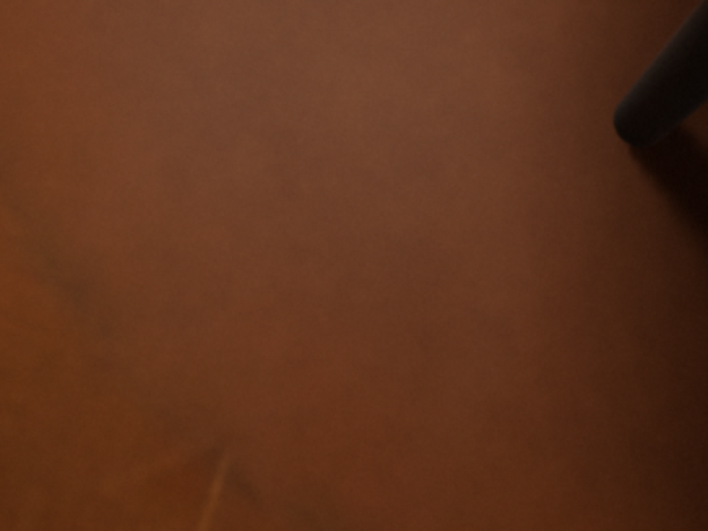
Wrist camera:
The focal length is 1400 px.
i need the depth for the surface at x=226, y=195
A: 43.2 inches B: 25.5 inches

A

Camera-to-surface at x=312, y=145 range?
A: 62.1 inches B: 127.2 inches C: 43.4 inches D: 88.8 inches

C

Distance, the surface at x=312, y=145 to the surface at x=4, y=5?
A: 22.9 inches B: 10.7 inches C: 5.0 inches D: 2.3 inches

B

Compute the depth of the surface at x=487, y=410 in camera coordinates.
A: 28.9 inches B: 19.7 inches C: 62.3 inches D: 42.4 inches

D

